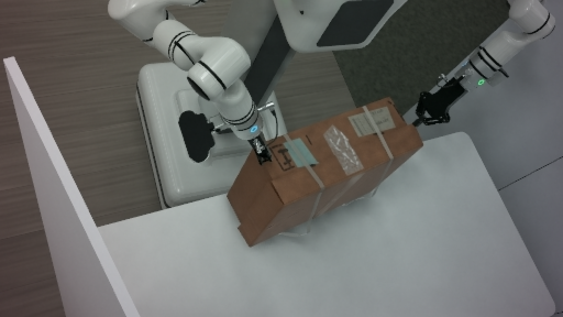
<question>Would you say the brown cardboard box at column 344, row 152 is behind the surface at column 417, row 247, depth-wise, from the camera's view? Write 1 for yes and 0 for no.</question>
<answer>0</answer>
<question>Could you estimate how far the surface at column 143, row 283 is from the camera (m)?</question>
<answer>1.22 meters.</answer>
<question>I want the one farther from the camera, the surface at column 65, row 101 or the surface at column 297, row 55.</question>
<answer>The surface at column 297, row 55.</answer>
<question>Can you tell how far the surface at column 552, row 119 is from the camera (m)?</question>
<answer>1.50 meters.</answer>
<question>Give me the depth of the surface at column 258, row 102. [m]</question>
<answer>1.74 meters.</answer>
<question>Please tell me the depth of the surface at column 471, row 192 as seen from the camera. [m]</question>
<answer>1.62 meters.</answer>
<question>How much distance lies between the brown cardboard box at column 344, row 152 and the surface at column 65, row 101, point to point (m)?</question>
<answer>1.38 meters.</answer>
